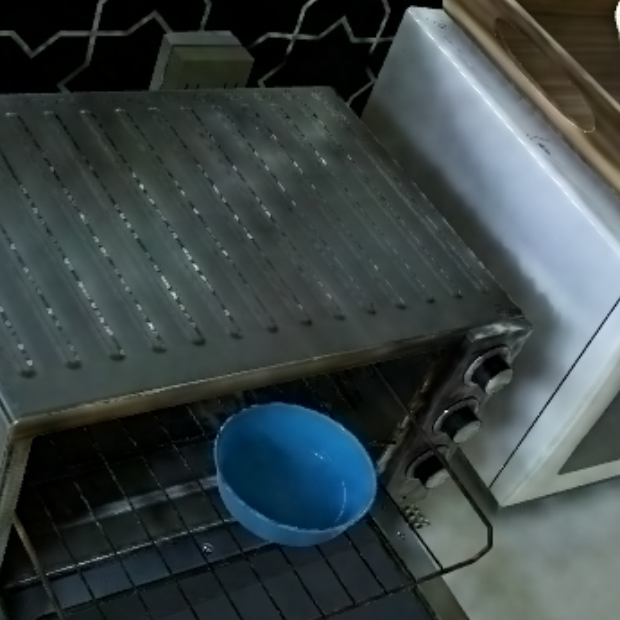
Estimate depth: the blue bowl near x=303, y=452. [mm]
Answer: 833mm.
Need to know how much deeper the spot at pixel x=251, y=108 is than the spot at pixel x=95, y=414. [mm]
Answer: 285mm.
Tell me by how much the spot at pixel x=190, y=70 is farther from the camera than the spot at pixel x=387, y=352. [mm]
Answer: 262mm more distance.
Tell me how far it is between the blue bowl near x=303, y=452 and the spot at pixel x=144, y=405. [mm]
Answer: It's about 173mm.
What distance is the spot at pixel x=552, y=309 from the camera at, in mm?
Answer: Around 968mm.
